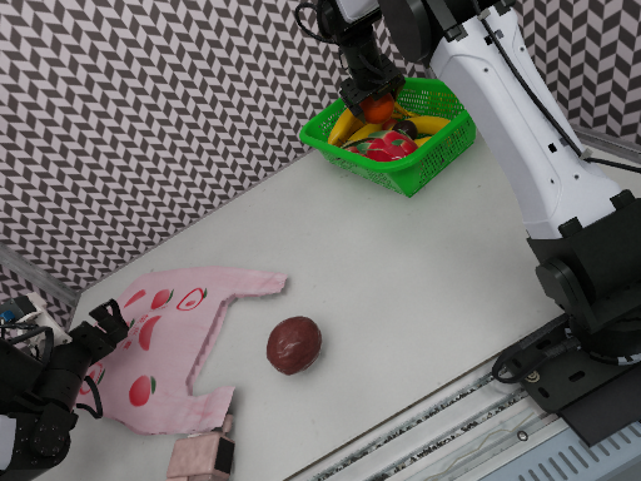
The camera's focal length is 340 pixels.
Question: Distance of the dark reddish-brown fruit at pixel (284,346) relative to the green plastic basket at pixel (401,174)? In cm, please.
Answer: 34.6 centimeters

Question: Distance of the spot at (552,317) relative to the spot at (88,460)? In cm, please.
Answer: 71.3 centimeters

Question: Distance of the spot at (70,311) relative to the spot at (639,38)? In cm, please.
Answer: 134.1 centimeters

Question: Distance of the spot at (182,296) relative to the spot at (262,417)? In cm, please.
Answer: 32.3 centimeters

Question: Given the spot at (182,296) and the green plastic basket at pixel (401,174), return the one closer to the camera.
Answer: The green plastic basket at pixel (401,174)

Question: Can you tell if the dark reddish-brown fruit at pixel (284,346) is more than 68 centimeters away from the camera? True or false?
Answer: False

